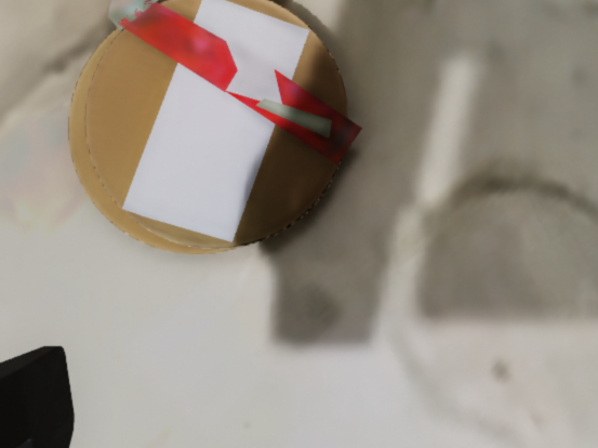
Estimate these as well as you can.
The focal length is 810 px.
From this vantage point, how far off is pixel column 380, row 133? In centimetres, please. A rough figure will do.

17 centimetres.

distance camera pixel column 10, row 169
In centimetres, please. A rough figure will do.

18 centimetres.

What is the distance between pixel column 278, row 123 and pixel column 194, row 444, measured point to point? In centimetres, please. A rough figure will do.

7 centimetres.

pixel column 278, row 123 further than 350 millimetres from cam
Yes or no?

No.

